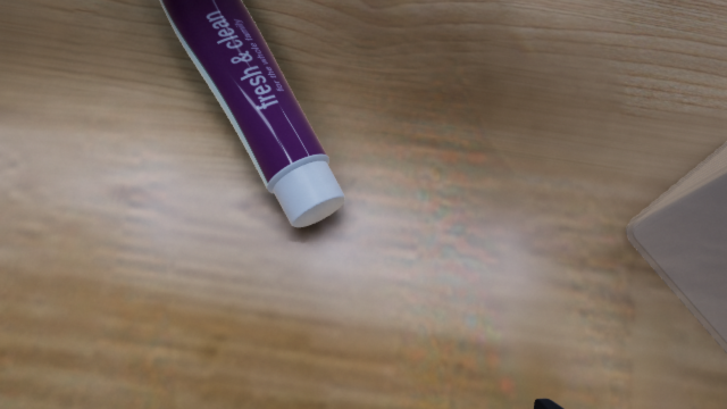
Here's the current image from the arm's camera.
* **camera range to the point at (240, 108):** 20.8 cm
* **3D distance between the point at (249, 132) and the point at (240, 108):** 1.1 cm
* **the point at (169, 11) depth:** 22.8 cm
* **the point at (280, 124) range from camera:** 20.4 cm
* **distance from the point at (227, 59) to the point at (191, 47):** 2.1 cm
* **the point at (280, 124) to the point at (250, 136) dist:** 1.4 cm
